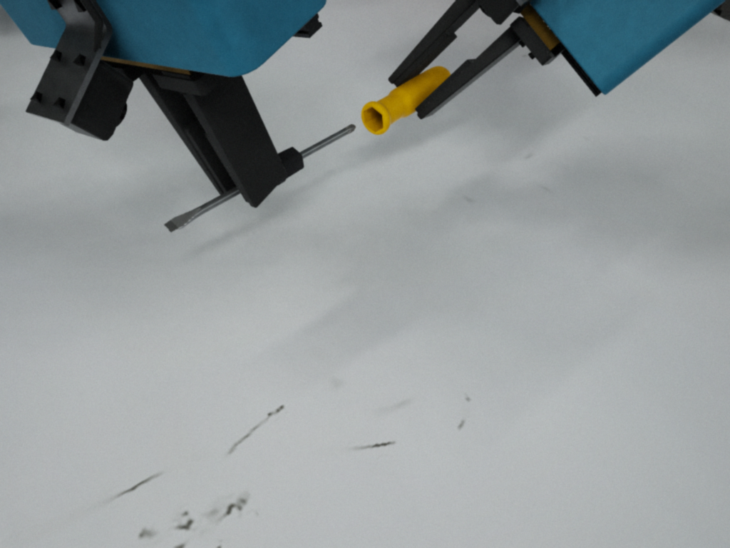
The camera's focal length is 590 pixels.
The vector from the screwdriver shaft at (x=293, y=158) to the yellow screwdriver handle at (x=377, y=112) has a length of seventy-nine millimetres.
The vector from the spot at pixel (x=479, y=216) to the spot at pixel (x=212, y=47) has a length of two hundred seventy millimetres.
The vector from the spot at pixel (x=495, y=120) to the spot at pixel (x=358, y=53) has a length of one hundred forty-seven millimetres.
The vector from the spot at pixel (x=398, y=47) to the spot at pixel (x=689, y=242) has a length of three hundred fourteen millimetres.
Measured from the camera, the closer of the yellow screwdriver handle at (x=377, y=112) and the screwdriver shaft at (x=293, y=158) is the screwdriver shaft.
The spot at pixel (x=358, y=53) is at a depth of five hundred fifty millimetres.
